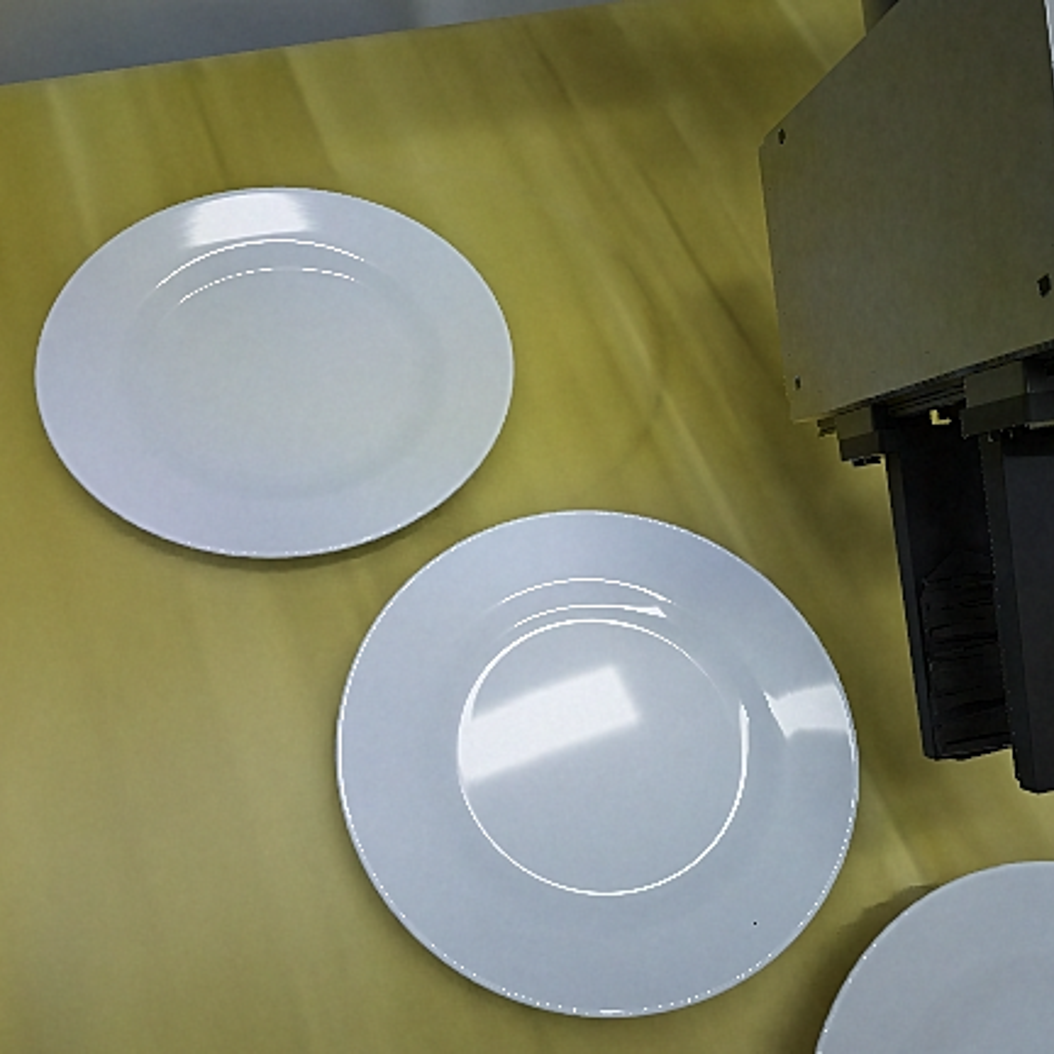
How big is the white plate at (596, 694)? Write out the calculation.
Actual span ≈ 14.3 cm
Edges: (336, 763), (858, 763)
Apparent span = 858 - 336 = 522 px
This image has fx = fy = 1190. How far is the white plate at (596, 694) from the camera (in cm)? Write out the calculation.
Depth = focal length · actual span / apparent span = 1190 · 14.3 / 522 = 32.6 cm
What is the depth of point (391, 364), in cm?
38.9
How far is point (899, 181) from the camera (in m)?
0.270
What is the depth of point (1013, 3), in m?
0.221
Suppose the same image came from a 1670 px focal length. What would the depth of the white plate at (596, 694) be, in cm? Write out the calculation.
Depth = focal length · actual span / apparent span = 1670 · 14.3 / 522 = 45.7 cm
